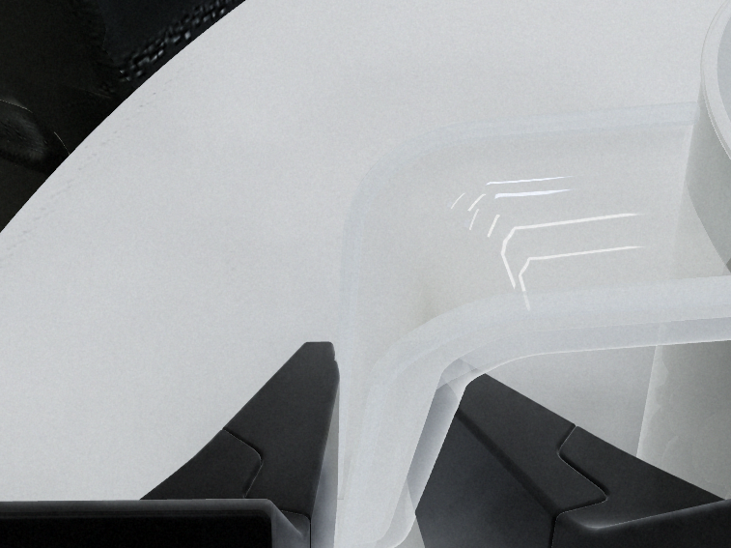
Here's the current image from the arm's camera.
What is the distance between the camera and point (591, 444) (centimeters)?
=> Approximately 7.5 centimetres.
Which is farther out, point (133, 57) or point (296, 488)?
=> The more distant is point (133, 57).
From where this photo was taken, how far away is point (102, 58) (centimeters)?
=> Around 42.9 centimetres.
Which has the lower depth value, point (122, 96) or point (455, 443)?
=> It looks like point (455, 443) is nearer.
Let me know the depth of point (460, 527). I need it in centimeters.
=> I'd estimate 8.4 centimetres.
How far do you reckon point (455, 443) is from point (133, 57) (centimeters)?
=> I'd say 40.7 centimetres.
